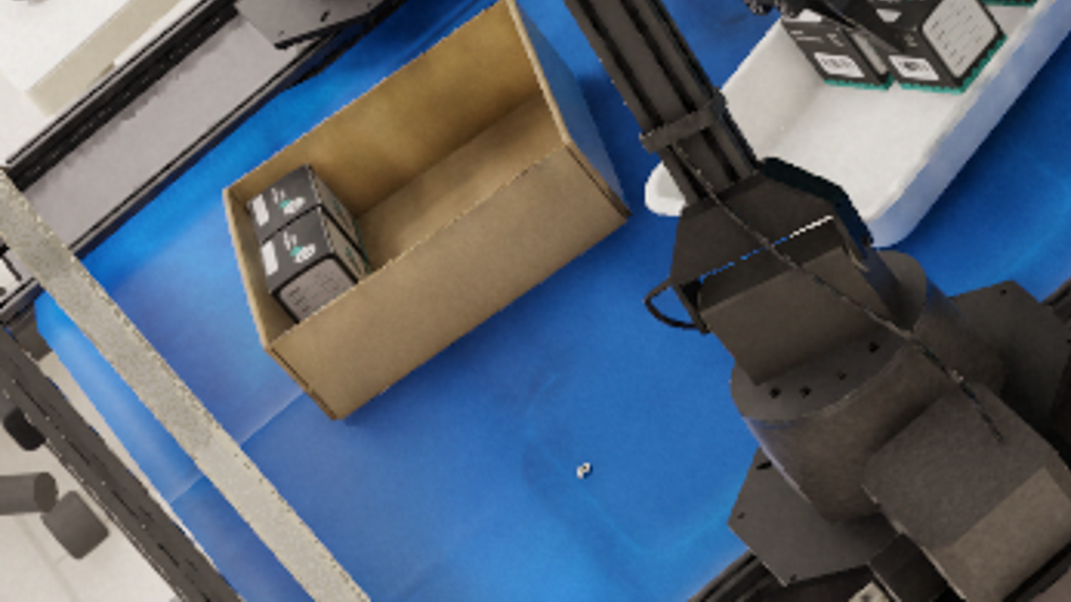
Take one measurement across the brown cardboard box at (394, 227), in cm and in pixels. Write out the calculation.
True span: about 24.3 cm
Opposite edges: (256, 323), (583, 98)
Span in pixels = sqrt((583 - 256)^2 + (323 - 98)^2) = 397 px
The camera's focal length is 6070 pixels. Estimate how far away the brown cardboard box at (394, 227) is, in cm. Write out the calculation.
Depth = focal length * true span / span in pixels = 6070 * 24.3 / 397 = 371.5 cm
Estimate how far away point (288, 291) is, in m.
3.72
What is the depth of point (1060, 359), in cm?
321.5
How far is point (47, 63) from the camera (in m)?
4.31
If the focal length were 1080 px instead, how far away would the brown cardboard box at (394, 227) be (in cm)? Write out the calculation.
Depth = focal length * true span / span in pixels = 1080 * 24.3 / 397 = 66.1 cm
